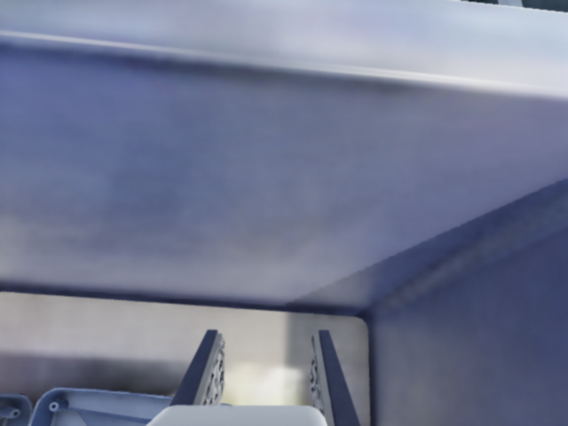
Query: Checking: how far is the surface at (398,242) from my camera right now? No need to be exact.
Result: Around 22 cm
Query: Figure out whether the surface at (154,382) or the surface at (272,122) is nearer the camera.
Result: The surface at (272,122)
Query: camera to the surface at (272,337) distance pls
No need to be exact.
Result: Around 36 cm
